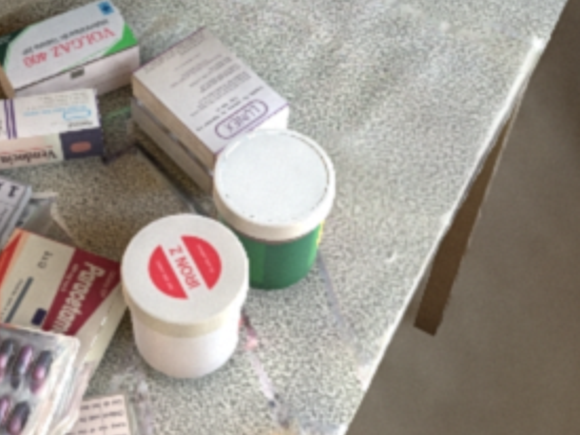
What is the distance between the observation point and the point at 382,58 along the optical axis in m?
0.964

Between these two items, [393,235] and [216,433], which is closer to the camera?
[216,433]

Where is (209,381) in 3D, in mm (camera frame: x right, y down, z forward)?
(-55, 112, 800)

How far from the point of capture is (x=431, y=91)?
0.948 m

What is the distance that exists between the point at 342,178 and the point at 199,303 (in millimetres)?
214

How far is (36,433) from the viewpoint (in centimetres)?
71.9

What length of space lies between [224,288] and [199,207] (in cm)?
15.5

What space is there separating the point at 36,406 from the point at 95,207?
0.189 meters

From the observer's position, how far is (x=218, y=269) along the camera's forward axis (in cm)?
73.9

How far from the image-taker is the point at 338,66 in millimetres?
957

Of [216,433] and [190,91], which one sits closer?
[216,433]

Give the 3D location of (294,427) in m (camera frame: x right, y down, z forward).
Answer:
(0.003, 0.141, 0.786)

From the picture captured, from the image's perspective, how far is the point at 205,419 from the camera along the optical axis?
785 mm

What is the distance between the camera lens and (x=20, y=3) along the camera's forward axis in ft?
3.200

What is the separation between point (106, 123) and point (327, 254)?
20.7 cm

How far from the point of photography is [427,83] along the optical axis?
3.124ft

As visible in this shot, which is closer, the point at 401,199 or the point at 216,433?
the point at 216,433
